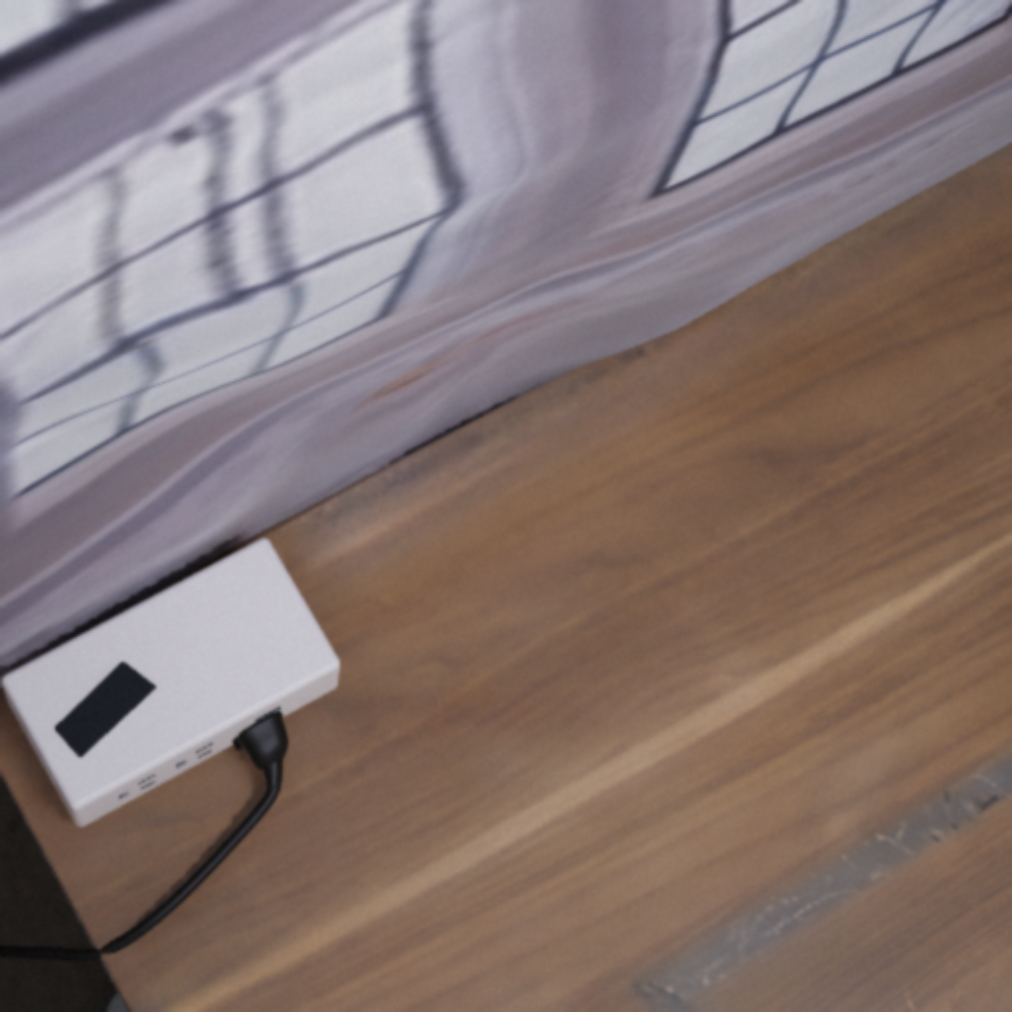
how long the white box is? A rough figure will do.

about 14cm

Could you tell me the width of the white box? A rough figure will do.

about 8cm

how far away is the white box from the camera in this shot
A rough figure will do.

about 133cm

